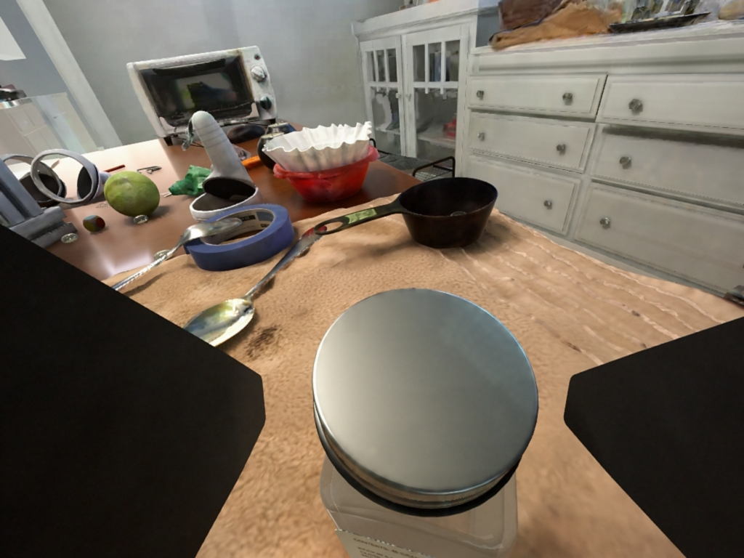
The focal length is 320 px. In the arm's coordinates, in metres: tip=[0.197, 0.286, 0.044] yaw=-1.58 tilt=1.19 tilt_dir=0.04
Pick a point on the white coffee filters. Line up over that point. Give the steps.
White coffee filters: pixel (304, 155)
Spot straight below the gripper: (426, 530)
Error right in the picture ≈ -0.090 m
Error up in the picture ≈ 0.336 m
Picture right, in the arm's axes = (cos(yaw), sin(yaw)) = (cos(-1.58), sin(-1.58)) = (-0.009, -1.000)
Picture up, in the arm's axes = (-sin(yaw), cos(yaw)) = (1.000, -0.009)
Move = error right × picture right + error up × picture up = -0.090 × (-0.009, -1.000) + 0.336 × (1.000, -0.009) = (0.337, 0.087) m
Goal = tip + move = (0.197, 0.286) + (0.337, 0.087) = (0.534, 0.373) m
Distance to move = √(0.337² + 0.087²) = 0.348 m
Lined up to begin with (within 0.02 m)? 0.348 ≥ 0.02, so no
